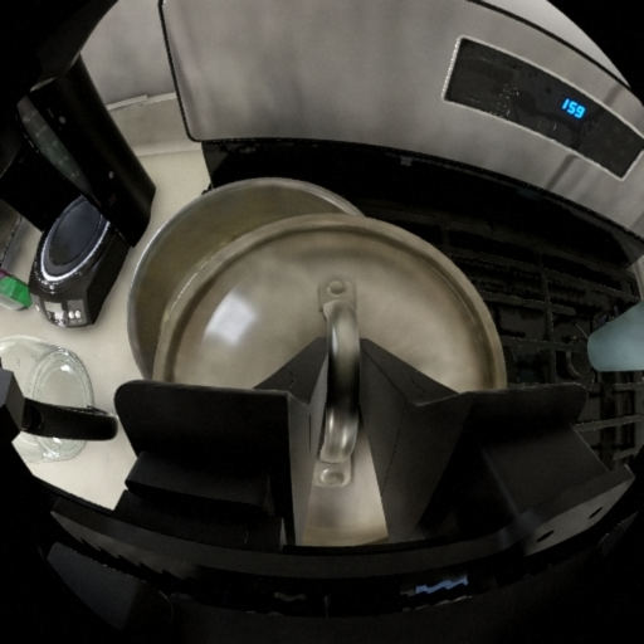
between the stove grate at (506, 235) and pixel (349, 351) which is further from camera
A) pixel (349, 351)
B) the stove grate at (506, 235)
B
Distance of pixel (283, 315) from the lens? I need it in inches. A rough figure will do.
6 inches
How much distance separates the camera from pixel (0, 230)?
A) 35 inches
B) 11 inches
C) 6 inches
D) 19 inches
B
Not the pixel distance, the real one: how far is pixel (0, 230) from the stove grate at (506, 235)?
A) 31 inches
B) 15 inches
A
Distance, pixel (619, 175) to pixel (283, 315)?
A) 29 inches
B) 16 inches
B
Is pixel (619, 175) more in the foreground than pixel (370, 462)?
A) No
B) Yes
A
From the camera, how far is pixel (532, 165)?
A) 16 inches
B) 9 inches
B
Compute the norm of the vector from pixel (532, 165) to pixel (349, 351).
A) 12 inches
B) 6 inches
A
